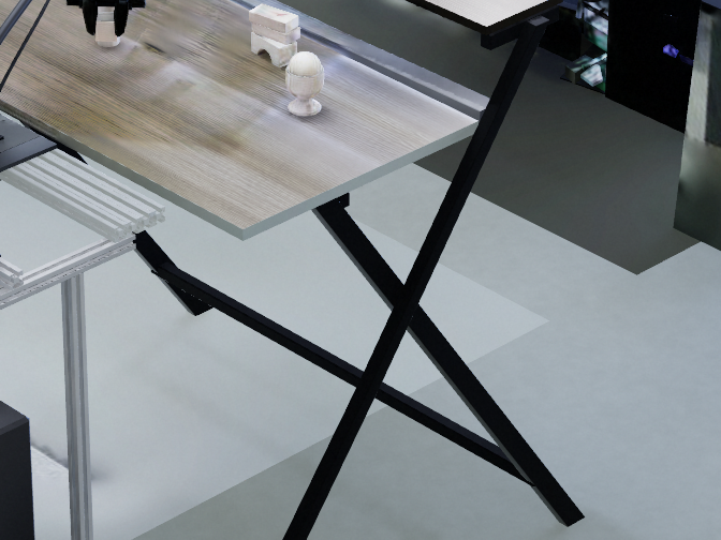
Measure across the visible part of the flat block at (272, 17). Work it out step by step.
Real span ≈ 6.5 cm
Endpoints: (250, 10), (296, 26)
Apparent span = √((296 - 250)² + (26 - 10)²) = 49 px
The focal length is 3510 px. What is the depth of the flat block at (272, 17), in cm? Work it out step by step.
Distance = focal length · real span / apparent span = 3510 · 6.5 / 49 = 465.6 cm
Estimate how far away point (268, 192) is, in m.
4.253
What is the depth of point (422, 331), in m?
4.499
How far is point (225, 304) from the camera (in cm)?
517.5
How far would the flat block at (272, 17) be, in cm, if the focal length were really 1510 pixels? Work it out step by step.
Distance = focal length · real span / apparent span = 1510 · 6.5 / 49 = 200.3 cm
